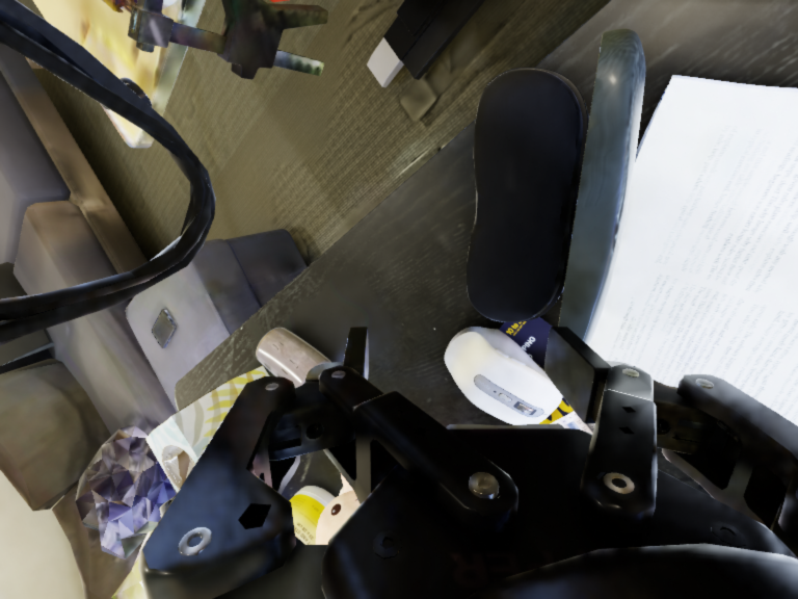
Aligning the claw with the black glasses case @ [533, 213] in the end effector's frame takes 6.2 cm right and 4.4 cm up.
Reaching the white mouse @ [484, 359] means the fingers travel 4.7 cm right, 7.2 cm down and 11.6 cm forward.
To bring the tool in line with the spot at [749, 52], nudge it right.
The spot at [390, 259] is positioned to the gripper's left.
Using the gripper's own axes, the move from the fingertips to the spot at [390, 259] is 2.6 cm left, 1.1 cm down and 20.2 cm forward.
